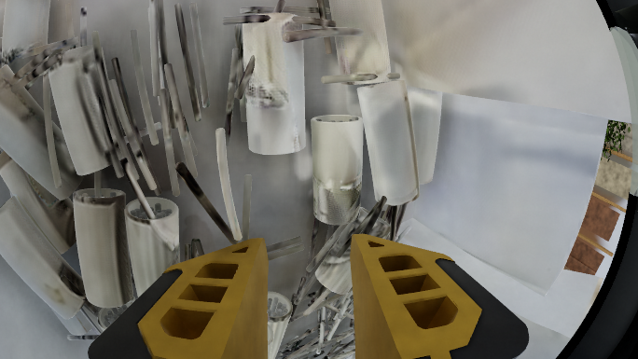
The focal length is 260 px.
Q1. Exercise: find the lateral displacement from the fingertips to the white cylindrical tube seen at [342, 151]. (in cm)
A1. 1.2 centimeters to the right

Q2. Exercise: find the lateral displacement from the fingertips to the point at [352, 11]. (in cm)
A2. 1.5 centimeters to the right

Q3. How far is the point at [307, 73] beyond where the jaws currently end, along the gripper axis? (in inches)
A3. 1.5 inches

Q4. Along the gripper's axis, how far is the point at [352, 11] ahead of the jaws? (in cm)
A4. 2.9 centimeters

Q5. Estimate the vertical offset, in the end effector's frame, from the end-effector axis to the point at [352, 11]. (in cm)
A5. 8.0 centimeters up

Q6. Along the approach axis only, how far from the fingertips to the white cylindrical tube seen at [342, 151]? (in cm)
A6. 1.6 centimeters

